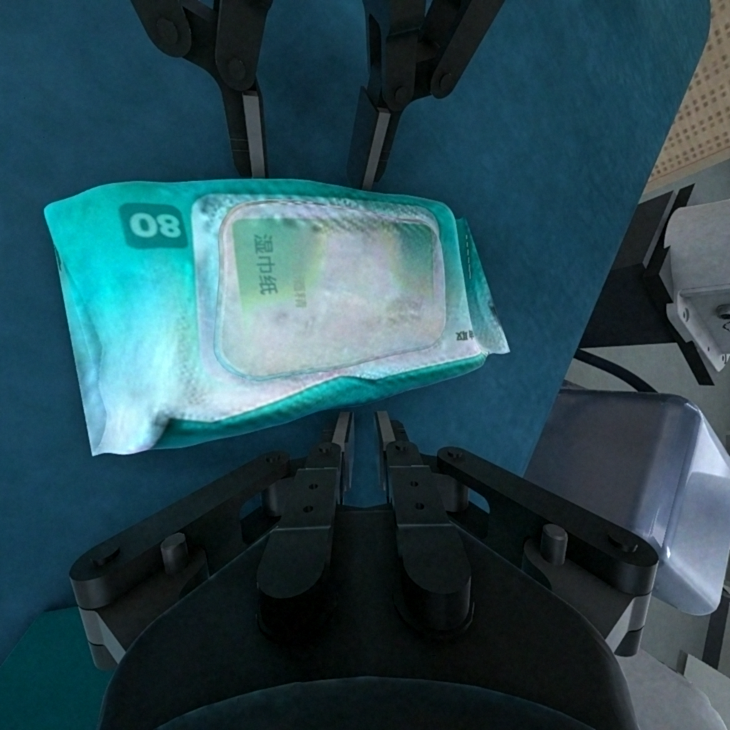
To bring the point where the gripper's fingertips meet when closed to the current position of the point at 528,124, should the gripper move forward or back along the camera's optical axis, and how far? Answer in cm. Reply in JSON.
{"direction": "forward", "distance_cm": 10.1}

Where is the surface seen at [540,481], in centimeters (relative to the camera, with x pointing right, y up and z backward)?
(23.4, -15.5, -39.2)

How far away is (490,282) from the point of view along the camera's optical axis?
0.745 ft

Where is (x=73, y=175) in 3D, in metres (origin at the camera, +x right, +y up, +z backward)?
(-0.120, 0.078, -0.121)

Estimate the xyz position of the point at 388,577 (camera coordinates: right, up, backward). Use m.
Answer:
(0.005, -0.043, -0.060)

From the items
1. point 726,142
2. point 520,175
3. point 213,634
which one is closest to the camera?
point 213,634

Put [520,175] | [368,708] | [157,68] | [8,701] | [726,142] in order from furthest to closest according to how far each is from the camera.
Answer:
[726,142], [520,175], [157,68], [8,701], [368,708]

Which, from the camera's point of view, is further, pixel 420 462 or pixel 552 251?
pixel 552 251

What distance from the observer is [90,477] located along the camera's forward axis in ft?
0.400

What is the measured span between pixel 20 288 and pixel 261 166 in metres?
0.106

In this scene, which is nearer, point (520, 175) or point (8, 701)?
point (8, 701)

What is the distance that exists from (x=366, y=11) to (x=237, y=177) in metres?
0.085

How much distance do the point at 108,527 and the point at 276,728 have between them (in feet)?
0.498

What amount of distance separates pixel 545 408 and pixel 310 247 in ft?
0.792

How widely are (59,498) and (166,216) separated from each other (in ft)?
0.391

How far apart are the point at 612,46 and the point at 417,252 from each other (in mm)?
416

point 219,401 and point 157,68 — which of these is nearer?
point 219,401

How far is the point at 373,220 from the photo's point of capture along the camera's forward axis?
0.402ft

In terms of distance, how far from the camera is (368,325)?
12.7cm

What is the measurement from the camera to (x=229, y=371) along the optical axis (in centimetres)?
10.4

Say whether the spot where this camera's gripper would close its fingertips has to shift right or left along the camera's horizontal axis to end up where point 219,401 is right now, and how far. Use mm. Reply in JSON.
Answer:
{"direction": "left", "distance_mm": 50}

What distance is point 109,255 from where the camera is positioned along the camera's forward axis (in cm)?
9.4

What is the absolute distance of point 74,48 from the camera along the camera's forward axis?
122mm

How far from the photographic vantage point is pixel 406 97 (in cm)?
11.9

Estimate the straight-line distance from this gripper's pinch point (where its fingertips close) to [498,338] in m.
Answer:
0.104

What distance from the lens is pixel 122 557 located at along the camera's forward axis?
65mm

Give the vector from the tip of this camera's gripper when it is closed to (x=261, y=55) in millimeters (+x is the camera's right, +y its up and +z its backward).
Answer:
(-54, 199, -5)
